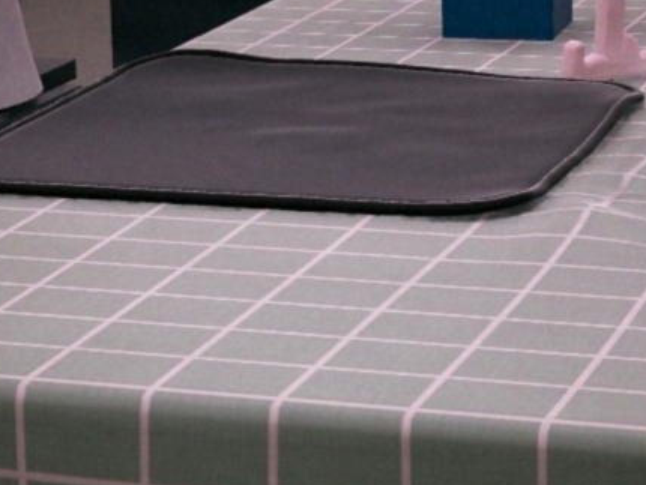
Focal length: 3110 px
Q: closest to cam between pixel x=298, y=425 and the black mat near x=137, y=153?
A: Pixel x=298, y=425.
Q: the depth at the wire stand near x=603, y=65?
A: 1.61 m.
Q: what depth is pixel x=295, y=126 at
A: 1.50 m.
Q: I need to know which of pixel x=552, y=21 and pixel x=274, y=316 is farther from the camera.
A: Pixel x=552, y=21.
Q: How far away does pixel x=233, y=265 sit from the point where this was shot?
A: 1.27 m.
Q: Give me the range from the camera to pixel x=609, y=240.
A: 1.28 m.
Q: please estimate depth for pixel x=194, y=362
A: 1.13 m.
